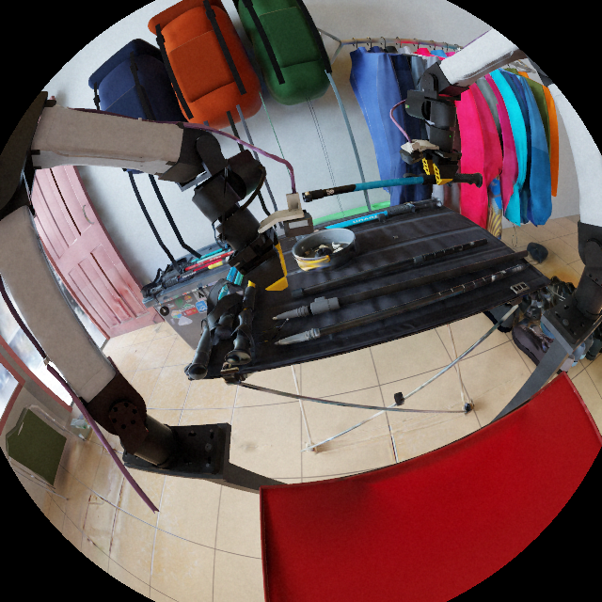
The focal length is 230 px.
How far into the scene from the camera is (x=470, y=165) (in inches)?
22.24

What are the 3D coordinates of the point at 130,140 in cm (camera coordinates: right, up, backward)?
(-18.4, 17.3, -15.6)

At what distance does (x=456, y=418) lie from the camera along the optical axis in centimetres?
56.1

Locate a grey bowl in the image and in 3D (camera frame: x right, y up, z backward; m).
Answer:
(341, 257), at (0.088, 0.094, -0.486)

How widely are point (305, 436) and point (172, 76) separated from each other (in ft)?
4.497

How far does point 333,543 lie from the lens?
0.162 m

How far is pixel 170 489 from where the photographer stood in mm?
600

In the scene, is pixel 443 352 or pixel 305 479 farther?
pixel 443 352

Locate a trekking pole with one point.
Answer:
(197, 371)

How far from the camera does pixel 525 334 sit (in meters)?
0.584

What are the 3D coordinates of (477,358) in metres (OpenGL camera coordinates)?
(0.673, -0.221, -0.680)

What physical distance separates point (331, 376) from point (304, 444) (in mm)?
288

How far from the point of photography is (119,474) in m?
0.656

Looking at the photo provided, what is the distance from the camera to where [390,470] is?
0.210m

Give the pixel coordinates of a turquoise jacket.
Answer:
[511,212]

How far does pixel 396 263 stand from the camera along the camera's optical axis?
42.5 centimetres

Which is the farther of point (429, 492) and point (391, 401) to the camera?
point (391, 401)

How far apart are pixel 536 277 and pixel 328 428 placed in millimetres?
738

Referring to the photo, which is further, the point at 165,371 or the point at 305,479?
the point at 165,371

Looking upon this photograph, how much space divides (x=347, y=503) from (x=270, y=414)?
664 mm
